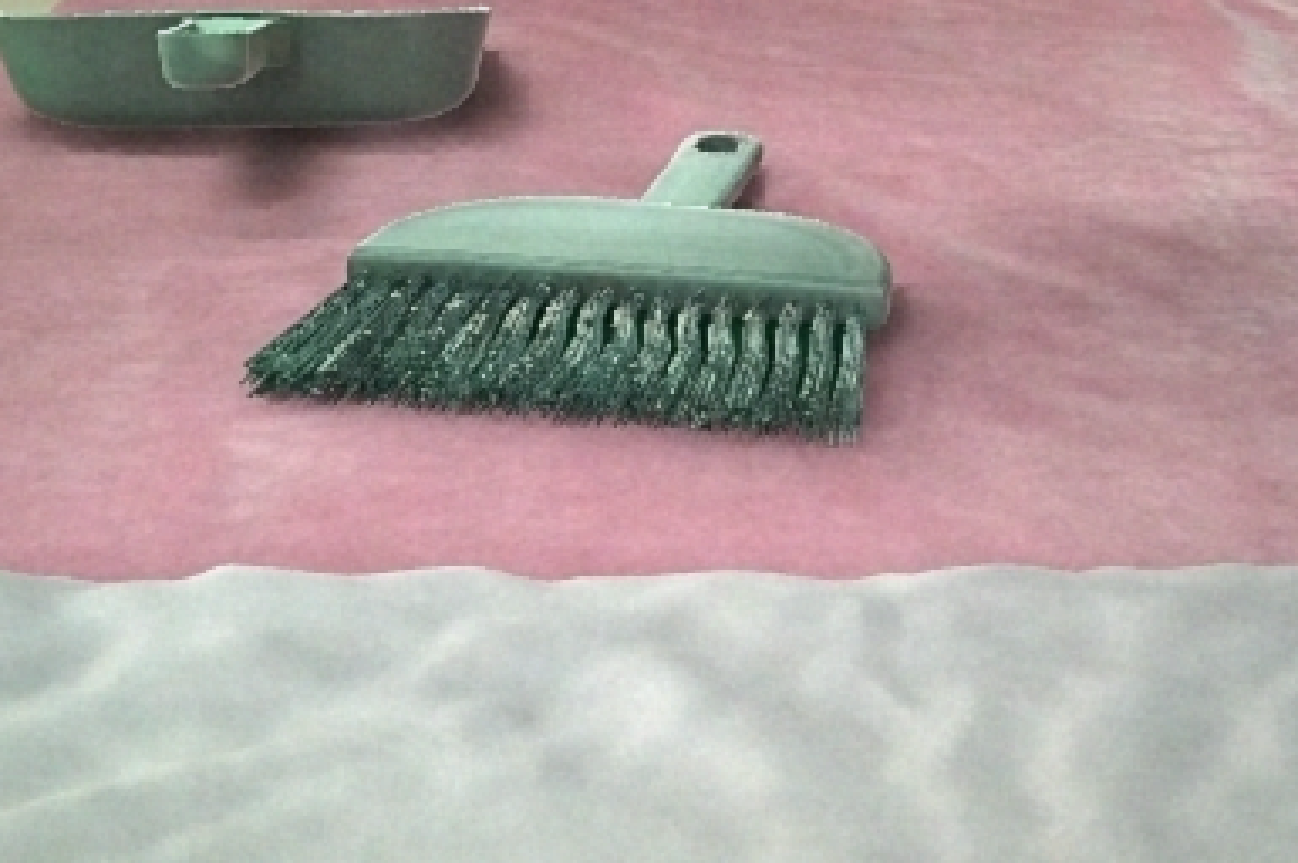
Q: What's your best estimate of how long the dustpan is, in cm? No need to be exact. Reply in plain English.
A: The estimated length of the dustpan is 13cm.
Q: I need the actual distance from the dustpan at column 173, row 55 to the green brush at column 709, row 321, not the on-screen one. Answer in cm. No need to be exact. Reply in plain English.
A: The actual distance between the dustpan at column 173, row 55 and the green brush at column 709, row 321 is close to 16cm.
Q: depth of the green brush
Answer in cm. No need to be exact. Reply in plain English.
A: The distance from the camera to the green brush is 45cm.
